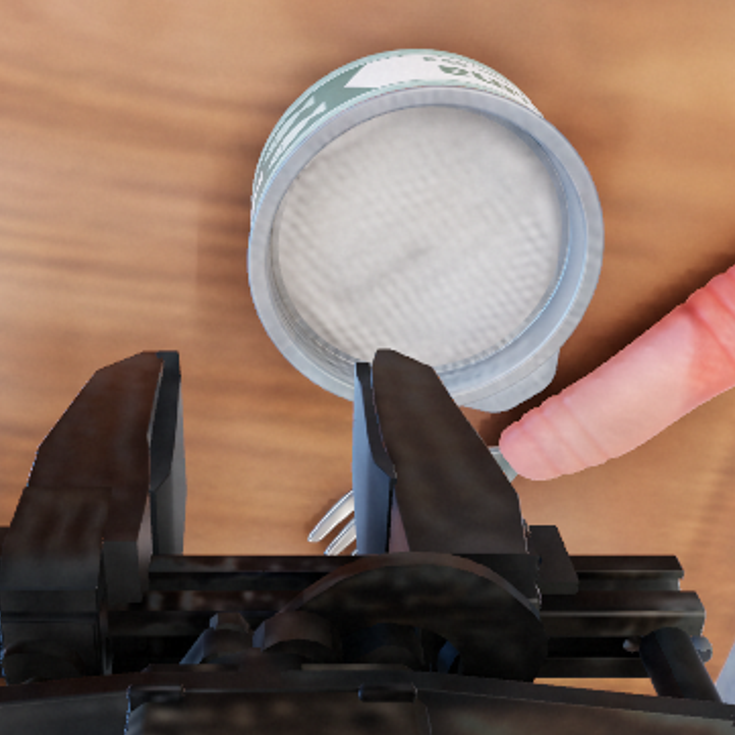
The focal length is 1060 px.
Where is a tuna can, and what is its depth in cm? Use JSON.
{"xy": [448, 259], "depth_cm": 20.3}
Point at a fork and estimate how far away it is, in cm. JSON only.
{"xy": [611, 406], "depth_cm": 22.4}
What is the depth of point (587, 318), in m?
0.235
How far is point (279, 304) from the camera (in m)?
0.204
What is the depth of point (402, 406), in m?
0.141
